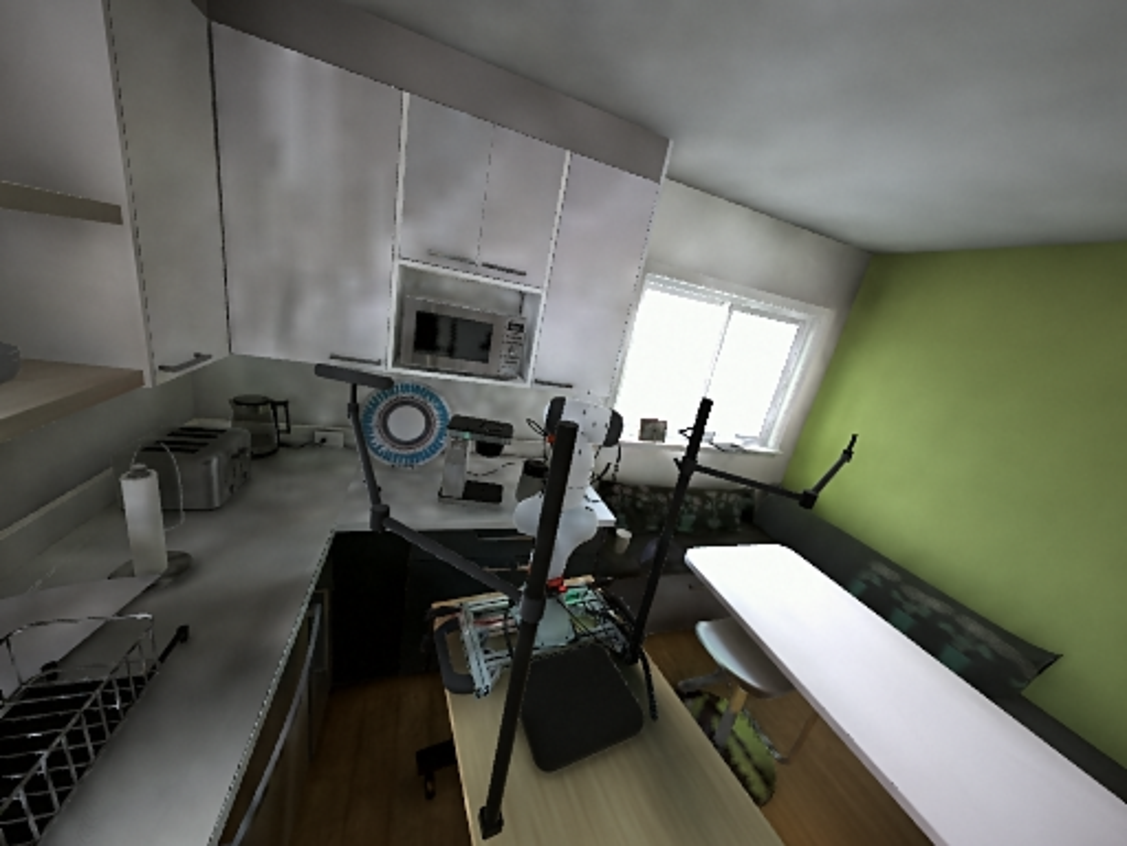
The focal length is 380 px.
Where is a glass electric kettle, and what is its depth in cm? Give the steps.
Position in the image: (252, 417)
Edge pixels: (260, 394), (260, 457)
Span in the image = 457 − 394 = 63 px
Physical span ≈ 26.6 cm
Depth = focal length × physical span ÷ span in the image = 380 × 26.6 ÷ 63 = 160.4 cm
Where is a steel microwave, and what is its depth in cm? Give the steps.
Position in the image: (450, 322)
Edge pixels: (403, 328), (523, 345)
Span in the image = √((523 − 403)² + (345 − 328)²) = 121 px
Physical span ≈ 47.5 cm
Depth = focal length × physical span ÷ span in the image = 380 × 47.5 ÷ 121 = 149.2 cm
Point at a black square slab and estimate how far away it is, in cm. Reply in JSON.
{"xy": [588, 719], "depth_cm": 92.4}
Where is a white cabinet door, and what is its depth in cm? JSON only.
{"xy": [177, 45], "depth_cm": 93.1}
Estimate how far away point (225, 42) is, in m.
1.06
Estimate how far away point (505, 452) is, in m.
2.15
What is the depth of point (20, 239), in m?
0.80
